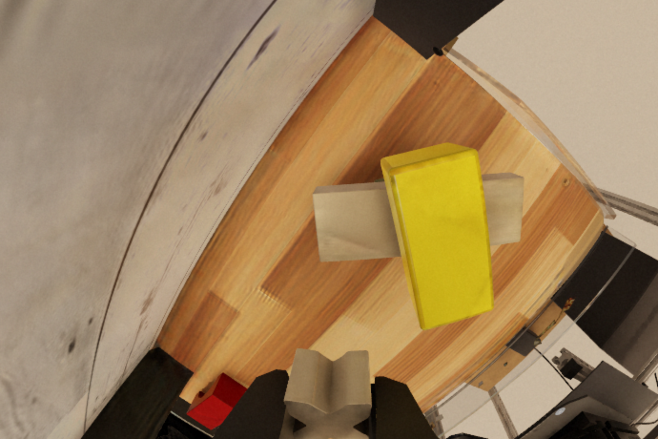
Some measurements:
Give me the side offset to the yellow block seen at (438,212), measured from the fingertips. Around 33 mm to the right.
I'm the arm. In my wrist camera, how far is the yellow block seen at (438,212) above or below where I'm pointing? Roughly 61 mm up.
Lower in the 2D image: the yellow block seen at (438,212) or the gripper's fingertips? In the 2D image, the gripper's fingertips appear lower than the yellow block seen at (438,212).
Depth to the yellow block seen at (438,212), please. Roughly 92 mm from the viewpoint.
